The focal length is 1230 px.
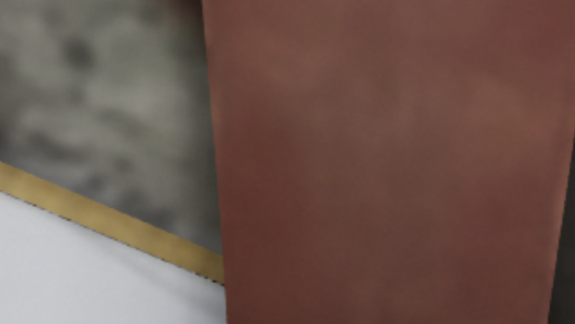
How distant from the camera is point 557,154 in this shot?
0.399 feet

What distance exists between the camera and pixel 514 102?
0.395 ft

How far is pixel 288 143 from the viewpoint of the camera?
0.124 meters

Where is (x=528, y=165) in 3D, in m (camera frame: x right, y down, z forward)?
(0.024, 0.000, 0.122)

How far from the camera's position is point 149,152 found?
13.7 cm

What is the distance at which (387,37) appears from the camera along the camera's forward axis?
4.74 inches

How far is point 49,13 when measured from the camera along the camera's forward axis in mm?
132

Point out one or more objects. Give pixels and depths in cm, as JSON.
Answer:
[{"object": "red-brown sanding block", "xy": [424, 49], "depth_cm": 12.0}]

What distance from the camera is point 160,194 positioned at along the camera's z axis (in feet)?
0.454

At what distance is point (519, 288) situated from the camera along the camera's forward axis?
12.6 cm
